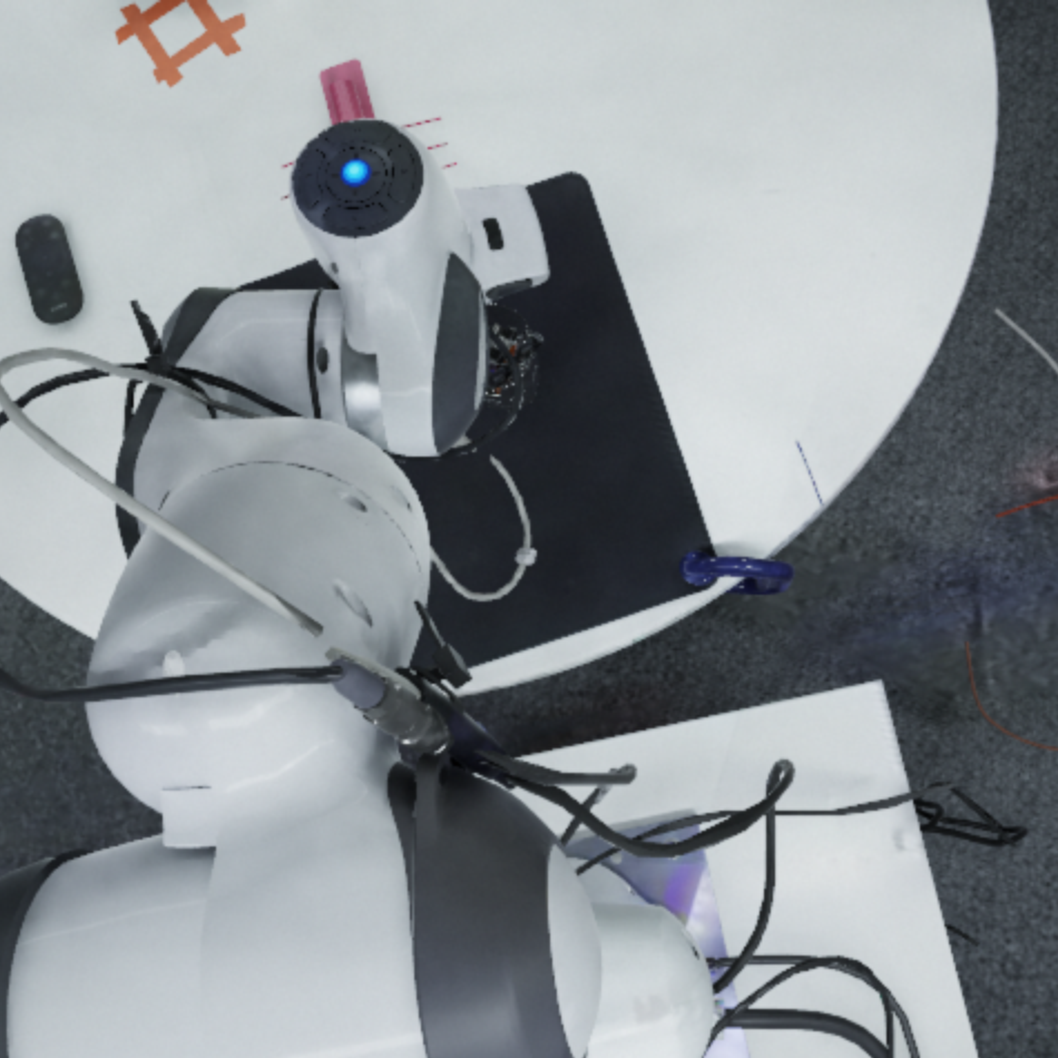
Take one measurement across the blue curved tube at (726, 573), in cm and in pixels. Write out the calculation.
True size ≈ 9.9 cm
Endpoints: (679, 568), (790, 581)
Size in pixels = sqrt((790 - 679)^2 + (581 - 568)^2) = 112 px
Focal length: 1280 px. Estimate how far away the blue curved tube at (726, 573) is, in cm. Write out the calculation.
Distance from the camera = focal length * true size / size in pixels = 1280 * 9.9 / 112 = 113.1 cm
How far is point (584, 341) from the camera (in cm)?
120.4
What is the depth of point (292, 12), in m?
1.319
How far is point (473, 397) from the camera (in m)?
0.712
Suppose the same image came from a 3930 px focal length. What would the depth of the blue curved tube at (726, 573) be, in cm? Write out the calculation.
Distance from the camera = focal length * true size / size in pixels = 3930 * 9.9 / 112 = 347.4 cm
